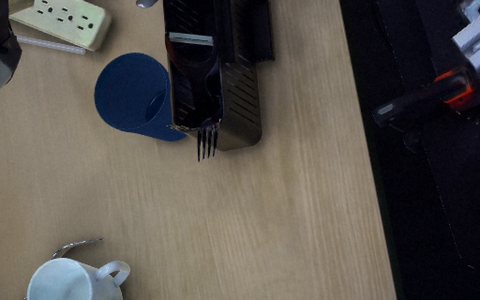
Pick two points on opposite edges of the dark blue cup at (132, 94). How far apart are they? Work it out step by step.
Actual span ~ 9.0 cm
Opposite edges: (121, 55), (145, 135)
Span in the image = sqrt((145 - 121)**2 + (135 - 55)**2) = 84 px
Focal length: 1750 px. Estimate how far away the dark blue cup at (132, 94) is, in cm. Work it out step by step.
Depth = focal length * actual span / span in the image = 1750 * 9.0 / 84 = 187.5 cm
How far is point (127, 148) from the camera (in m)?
1.973
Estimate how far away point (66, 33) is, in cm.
200.1
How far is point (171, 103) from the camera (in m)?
1.839
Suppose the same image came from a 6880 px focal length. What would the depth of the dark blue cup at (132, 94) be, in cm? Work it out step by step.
Depth = focal length * actual span / span in the image = 6880 * 9.0 / 84 = 737.1 cm
